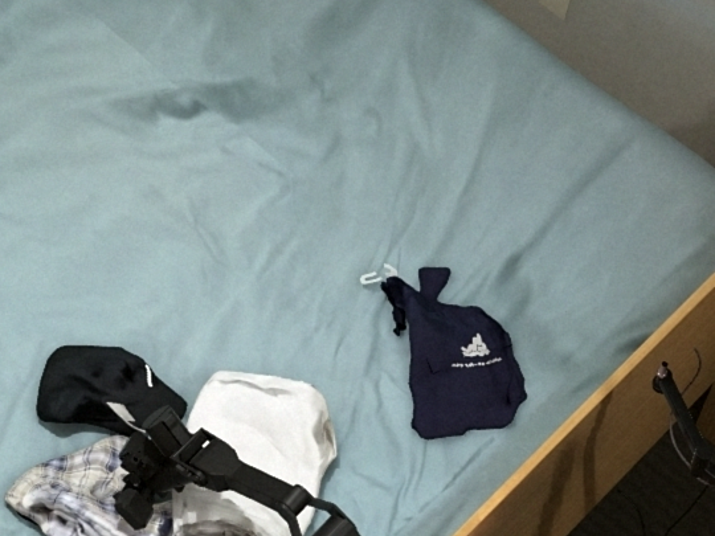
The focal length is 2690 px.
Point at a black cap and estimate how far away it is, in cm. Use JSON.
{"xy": [72, 389], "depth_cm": 456.8}
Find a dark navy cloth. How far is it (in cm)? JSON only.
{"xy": [448, 348], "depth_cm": 463.2}
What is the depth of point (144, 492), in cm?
440.4
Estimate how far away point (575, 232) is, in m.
4.839
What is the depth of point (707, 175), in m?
4.924
